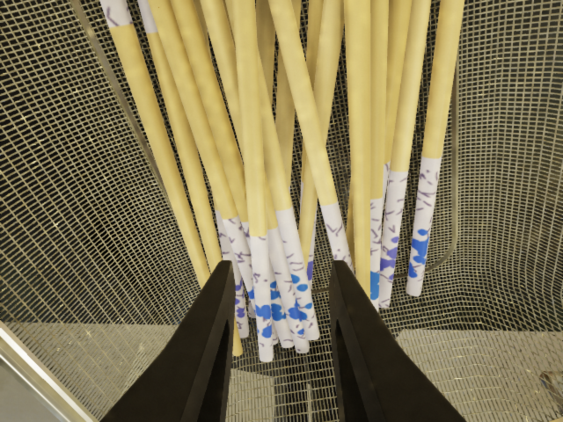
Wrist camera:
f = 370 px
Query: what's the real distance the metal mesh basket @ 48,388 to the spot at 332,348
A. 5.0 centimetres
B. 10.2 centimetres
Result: B. 10.2 centimetres
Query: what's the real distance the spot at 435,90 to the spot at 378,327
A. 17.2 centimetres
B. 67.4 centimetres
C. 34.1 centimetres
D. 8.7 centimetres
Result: D. 8.7 centimetres
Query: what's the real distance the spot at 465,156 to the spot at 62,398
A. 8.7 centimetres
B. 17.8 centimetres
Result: B. 17.8 centimetres
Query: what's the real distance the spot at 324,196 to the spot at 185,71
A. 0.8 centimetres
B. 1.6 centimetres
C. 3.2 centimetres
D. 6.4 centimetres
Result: D. 6.4 centimetres
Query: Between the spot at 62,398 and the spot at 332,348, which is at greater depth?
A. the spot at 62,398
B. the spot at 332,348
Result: A. the spot at 62,398
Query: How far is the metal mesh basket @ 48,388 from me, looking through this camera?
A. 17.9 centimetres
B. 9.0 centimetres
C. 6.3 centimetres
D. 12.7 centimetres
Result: D. 12.7 centimetres
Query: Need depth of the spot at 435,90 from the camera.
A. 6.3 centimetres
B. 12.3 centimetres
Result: B. 12.3 centimetres
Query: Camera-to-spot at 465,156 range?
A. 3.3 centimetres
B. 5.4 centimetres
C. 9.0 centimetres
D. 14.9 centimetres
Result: D. 14.9 centimetres
